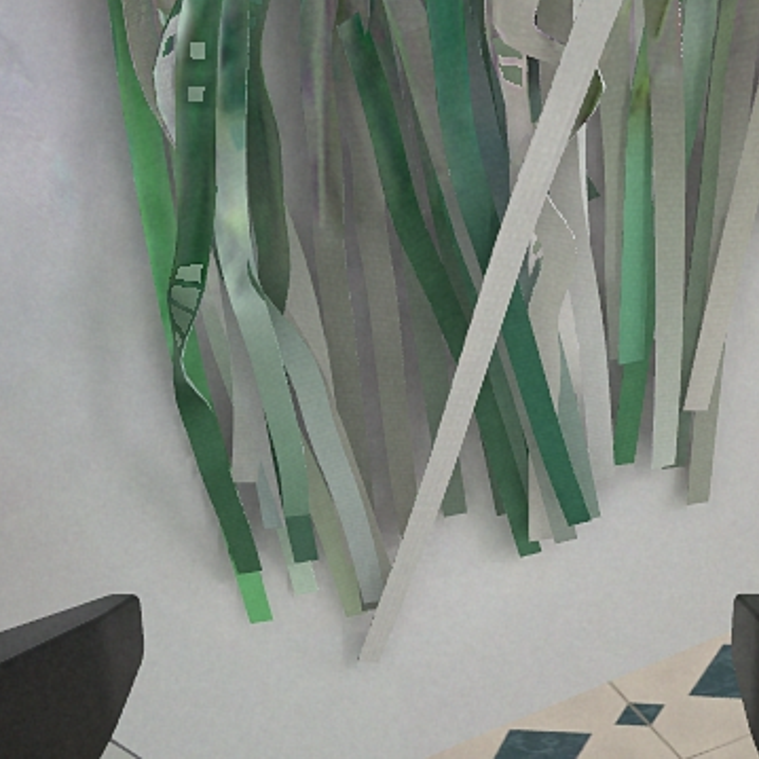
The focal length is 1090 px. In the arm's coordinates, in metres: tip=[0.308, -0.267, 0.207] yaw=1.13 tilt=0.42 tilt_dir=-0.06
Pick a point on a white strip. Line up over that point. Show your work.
White strip: at (502, 271)
Where the gripper would land: (364, 80)
Offset right in the picture ≈ 0.034 m
Offset up in the picture ≈ -0.050 m
Picture right, in the arm's axes = (cos(yaw), sin(yaw)) = (cos(1.13), sin(1.13)) = (0.427, 0.904)
Picture up, in the arm's axes = (-sin(yaw), cos(yaw)) = (-0.904, 0.427)
Move = offset right × picture right + offset up × picture up = 0.034 × (0.427, 0.904) + (-0.050) × (-0.904, 0.427) = (0.060, 0.009) m
New position = tip + move = (0.308, -0.267) + (0.060, 0.009) = (0.368, -0.258) m
Distance to move = √(0.060² + 0.009²) = 0.061 m
Lined up before the move (within 0.02 m)? 0.061 ≥ 0.02, so no
